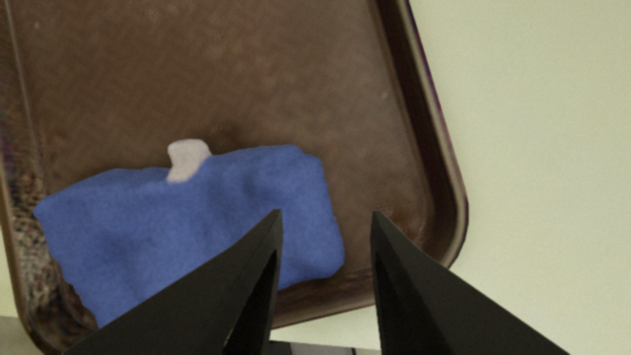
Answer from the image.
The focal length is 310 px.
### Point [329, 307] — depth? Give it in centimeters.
Approximately 20.3 centimeters

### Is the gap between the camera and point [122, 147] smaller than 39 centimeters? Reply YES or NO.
YES

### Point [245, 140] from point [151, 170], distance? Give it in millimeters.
Approximately 72 millimeters

